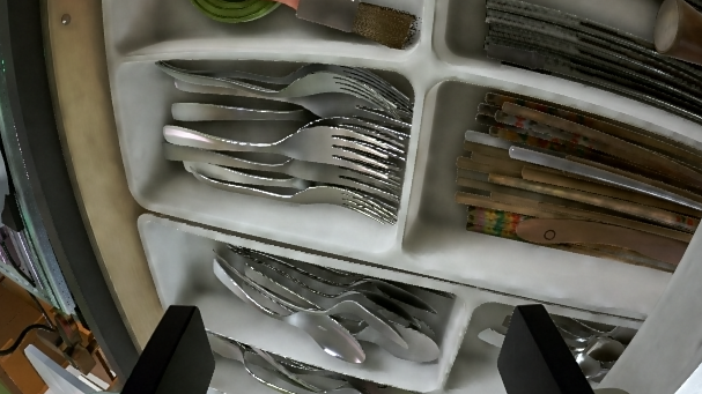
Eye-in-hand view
How far should you strafe to line up with the chopstick at <679, 151>?
Right 21.4cm.
Gripper frame: the chopstick at <679, 151>'s up/down offset from the tool axis?
Up 2.6cm.
Would the gripper have to move left or right to meet the fork at <315, 170>?
Left.
Which way and how far, horizontally and vertically, to line the fingers up with the dark grey utensil at <540, 61>?
Right 10.4cm, up 6.4cm.
My fingers need to get to the surface at <634, 109>. Left or right, up or down, forward or back, by how much each?
Right 15.3cm, up 4.9cm, forward 9.6cm.
How far should you strafe to line up with the metal utensil at <289, 295>?
Left 5.4cm.
